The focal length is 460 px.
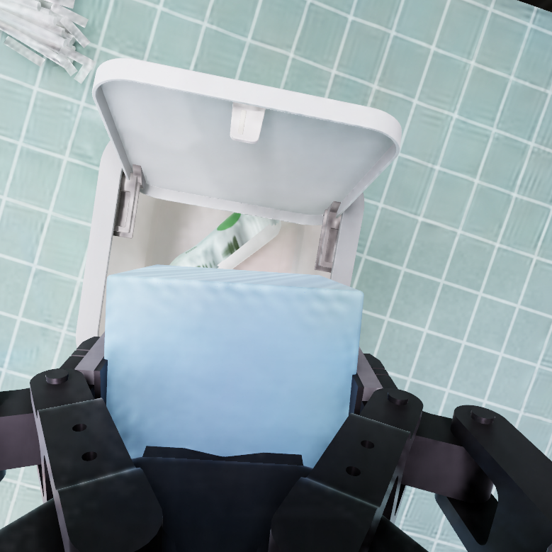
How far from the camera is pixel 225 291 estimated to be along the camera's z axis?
12.2 cm

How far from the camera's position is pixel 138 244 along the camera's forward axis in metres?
0.34

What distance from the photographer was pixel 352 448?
83mm

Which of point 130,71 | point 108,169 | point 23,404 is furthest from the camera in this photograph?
point 108,169

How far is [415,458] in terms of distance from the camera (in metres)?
0.11

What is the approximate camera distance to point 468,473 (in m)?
0.10

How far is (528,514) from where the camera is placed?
0.268 ft

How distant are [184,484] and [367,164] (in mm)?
159

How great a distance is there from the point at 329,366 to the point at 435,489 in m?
0.04

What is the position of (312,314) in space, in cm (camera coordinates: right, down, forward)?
(1.0, 1.0, 12.4)

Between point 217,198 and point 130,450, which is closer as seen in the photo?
point 130,450

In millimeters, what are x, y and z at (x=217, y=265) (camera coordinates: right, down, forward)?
(-48, -8, 368)

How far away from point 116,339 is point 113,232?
0.13 meters

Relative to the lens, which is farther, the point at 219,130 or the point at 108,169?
the point at 108,169

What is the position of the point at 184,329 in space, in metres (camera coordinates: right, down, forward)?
(-0.025, 0.014, 0.121)

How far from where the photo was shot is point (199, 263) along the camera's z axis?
14.33 inches

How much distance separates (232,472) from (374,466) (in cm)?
2.5

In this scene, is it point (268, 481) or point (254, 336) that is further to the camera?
point (254, 336)

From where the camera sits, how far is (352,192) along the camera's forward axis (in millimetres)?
229

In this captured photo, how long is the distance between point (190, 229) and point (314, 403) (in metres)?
0.30

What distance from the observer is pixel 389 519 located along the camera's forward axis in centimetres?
9.1

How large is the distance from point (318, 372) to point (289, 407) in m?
0.01

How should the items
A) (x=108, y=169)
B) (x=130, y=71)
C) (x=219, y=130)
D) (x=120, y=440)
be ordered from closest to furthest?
(x=120, y=440), (x=130, y=71), (x=219, y=130), (x=108, y=169)
